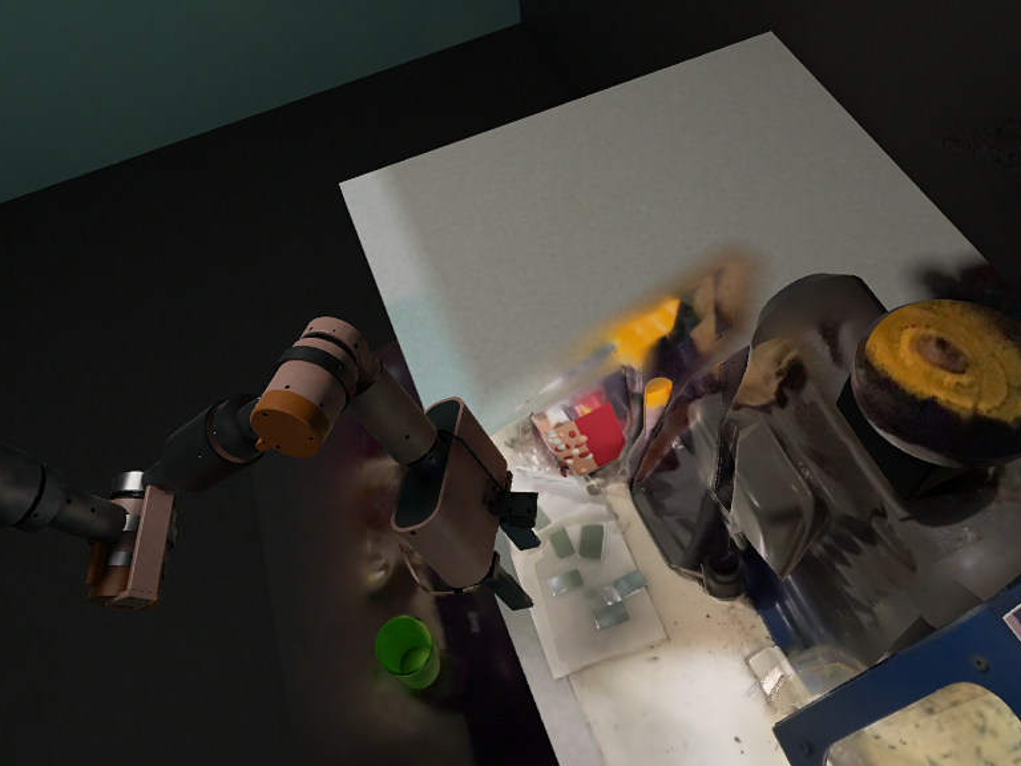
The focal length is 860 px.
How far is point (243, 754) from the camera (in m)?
1.572
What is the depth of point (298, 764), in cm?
131.0
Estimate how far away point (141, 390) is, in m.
2.052
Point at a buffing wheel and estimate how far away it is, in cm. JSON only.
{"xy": [948, 375], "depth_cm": 62.4}
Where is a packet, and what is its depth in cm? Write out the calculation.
Location: (594, 411)
Opposite edges: (549, 449), (631, 404)
Span in the image = √((631 − 549)² + (449 − 404)²) = 94 px
True span ≈ 10.2 cm
Distance = focal length × true span / span in the image = 860 × 10.2 / 94 = 93.3 cm
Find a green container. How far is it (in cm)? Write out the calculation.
Location: (411, 641)
Opposite edges: (377, 660), (435, 645)
Span in the image = √((435 − 377)² + (660 − 645)²) = 60 px
True span ≈ 8.7 cm
Distance = focal length × true span / span in the image = 860 × 8.7 / 60 = 124.7 cm
